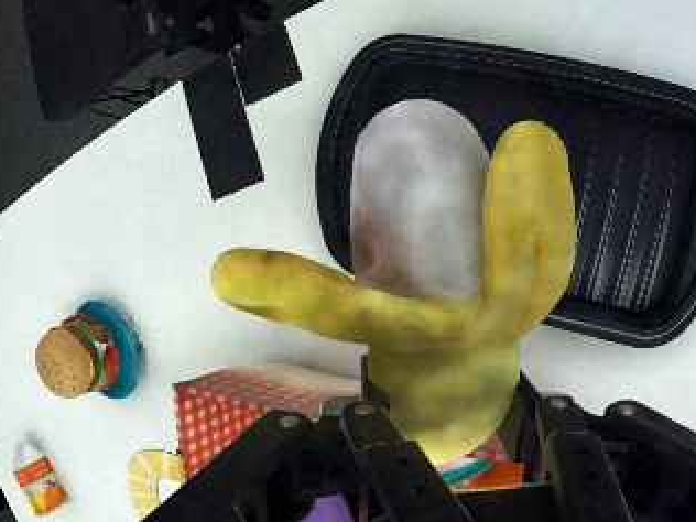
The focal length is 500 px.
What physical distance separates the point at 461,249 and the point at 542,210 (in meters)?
0.02

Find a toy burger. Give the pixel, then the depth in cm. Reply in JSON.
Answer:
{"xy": [80, 360], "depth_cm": 38.4}

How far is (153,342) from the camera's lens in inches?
16.54

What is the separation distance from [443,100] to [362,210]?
20.4 centimetres

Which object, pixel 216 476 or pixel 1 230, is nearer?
pixel 216 476

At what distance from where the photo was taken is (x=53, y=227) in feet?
1.49

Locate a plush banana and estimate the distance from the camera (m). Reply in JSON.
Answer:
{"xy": [457, 263], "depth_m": 0.117}

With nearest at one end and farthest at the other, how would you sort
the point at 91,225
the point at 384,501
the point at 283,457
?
1. the point at 384,501
2. the point at 283,457
3. the point at 91,225

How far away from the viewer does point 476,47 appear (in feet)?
0.87

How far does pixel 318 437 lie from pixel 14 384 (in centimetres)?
60.4

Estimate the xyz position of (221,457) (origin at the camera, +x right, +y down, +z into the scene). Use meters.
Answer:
(-0.026, 0.041, 0.096)

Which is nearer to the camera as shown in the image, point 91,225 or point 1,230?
point 91,225

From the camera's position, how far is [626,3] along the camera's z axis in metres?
0.25

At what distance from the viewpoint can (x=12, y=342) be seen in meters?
0.52

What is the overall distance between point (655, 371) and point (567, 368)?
6.1 cm

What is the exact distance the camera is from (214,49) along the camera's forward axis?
1.206 ft

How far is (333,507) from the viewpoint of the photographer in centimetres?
24.4

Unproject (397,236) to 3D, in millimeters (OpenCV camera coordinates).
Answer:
(12, -6, 120)

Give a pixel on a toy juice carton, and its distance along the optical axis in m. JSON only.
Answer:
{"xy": [40, 481], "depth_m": 0.499}

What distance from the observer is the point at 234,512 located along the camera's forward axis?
0.08 m
